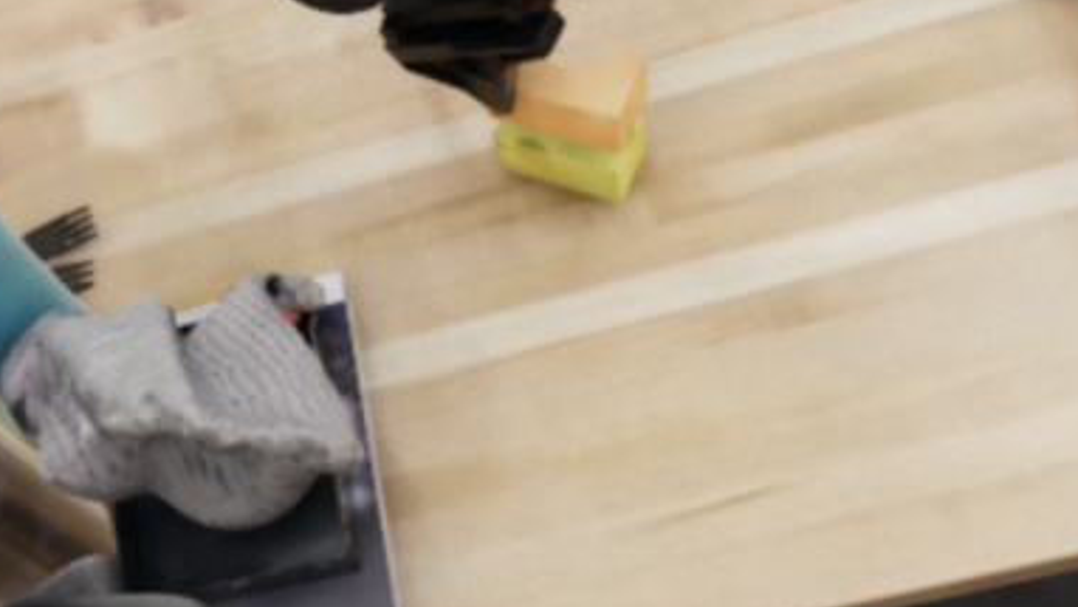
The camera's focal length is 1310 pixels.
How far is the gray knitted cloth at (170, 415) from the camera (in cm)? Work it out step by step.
Physical size ≈ 15.5 cm
Opposite edges: (37, 441), (338, 384)
Size in pixels = √((338 - 37)² + (441 - 384)²) = 306 px
Depth = focal length × physical size / size in pixels = 1310 × 15.5 / 306 = 66.4 cm
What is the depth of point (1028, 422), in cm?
65.4
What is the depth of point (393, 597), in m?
0.68
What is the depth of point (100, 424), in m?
0.64
